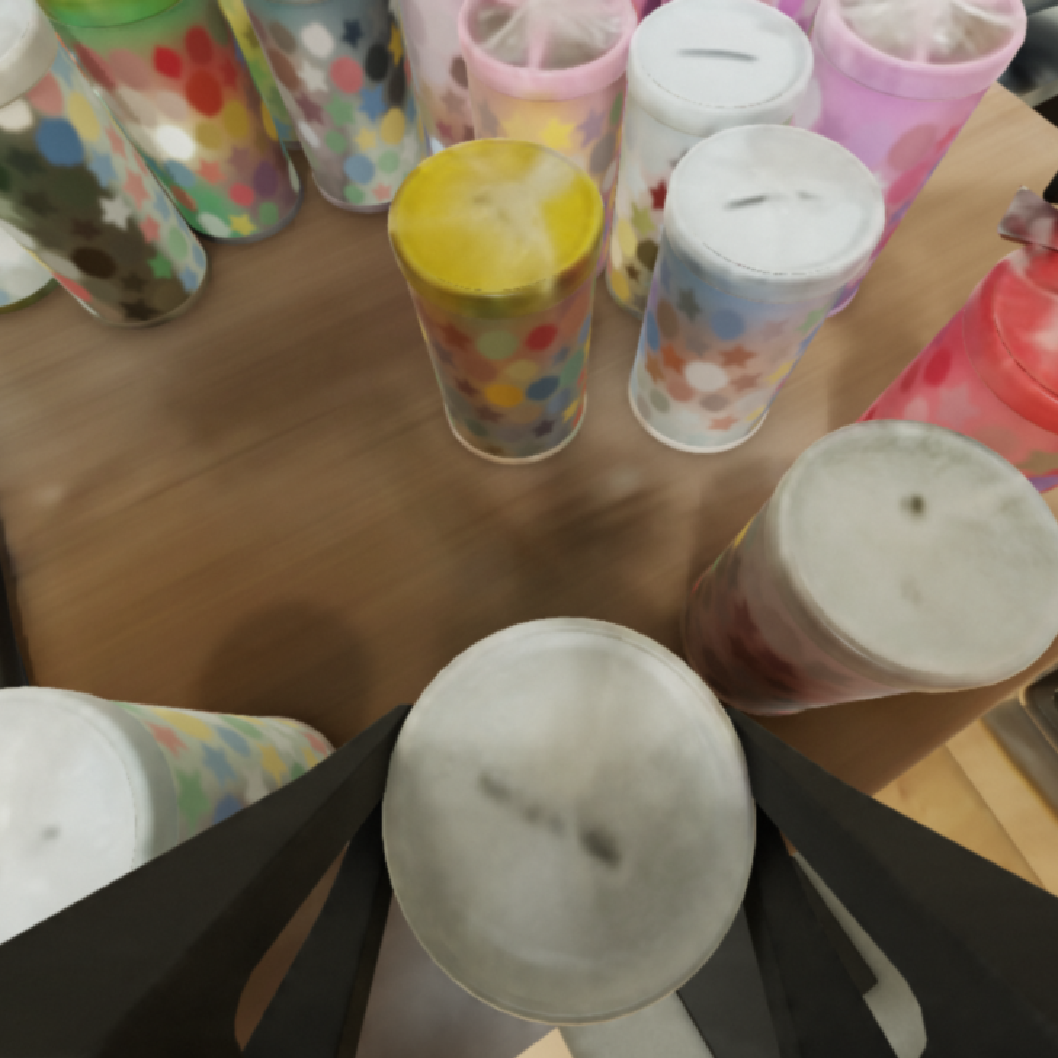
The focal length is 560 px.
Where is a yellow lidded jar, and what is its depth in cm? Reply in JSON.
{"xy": [486, 365], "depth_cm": 17.8}
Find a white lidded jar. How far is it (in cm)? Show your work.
Position in the image: (66, 196)
Edge pixels: (8, 234), (133, 146)
Size in pixels = sqrt((133 - 8)^2 + (234 - 146)^2) = 153 px
Real size: about 5.8 cm
Distance from the camera = focal length * real size / size in pixels = 560 * 5.8 / 153 = 21.2 cm
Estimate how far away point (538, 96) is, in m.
0.185
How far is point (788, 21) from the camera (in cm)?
18.7
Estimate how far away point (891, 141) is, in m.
0.184
